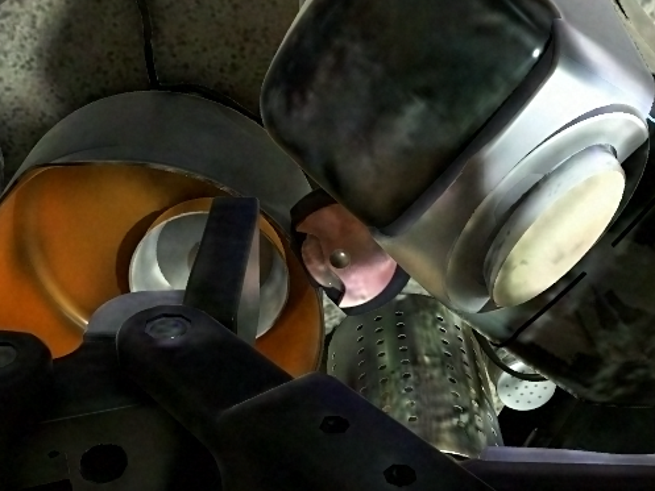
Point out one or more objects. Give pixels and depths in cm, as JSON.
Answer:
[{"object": "black power cord", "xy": [141, 3], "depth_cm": 63.6}]

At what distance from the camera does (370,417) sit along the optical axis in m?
0.095

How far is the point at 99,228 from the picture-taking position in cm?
72.3

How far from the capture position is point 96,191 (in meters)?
0.709

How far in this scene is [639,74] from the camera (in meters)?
0.258

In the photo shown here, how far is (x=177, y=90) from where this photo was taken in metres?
0.665

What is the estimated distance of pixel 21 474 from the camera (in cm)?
11.3

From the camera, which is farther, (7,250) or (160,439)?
(7,250)

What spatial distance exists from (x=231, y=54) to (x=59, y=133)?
4.86 inches

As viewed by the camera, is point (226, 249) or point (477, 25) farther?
point (477, 25)

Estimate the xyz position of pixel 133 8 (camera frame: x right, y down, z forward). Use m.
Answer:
(-0.126, -0.154, 0.653)

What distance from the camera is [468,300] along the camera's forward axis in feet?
0.893

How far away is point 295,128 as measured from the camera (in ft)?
0.914

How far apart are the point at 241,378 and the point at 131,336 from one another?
0.016m

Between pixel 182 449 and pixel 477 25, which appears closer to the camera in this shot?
pixel 182 449

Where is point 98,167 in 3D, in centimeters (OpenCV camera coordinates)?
(-16.0, -5.4, 70.1)
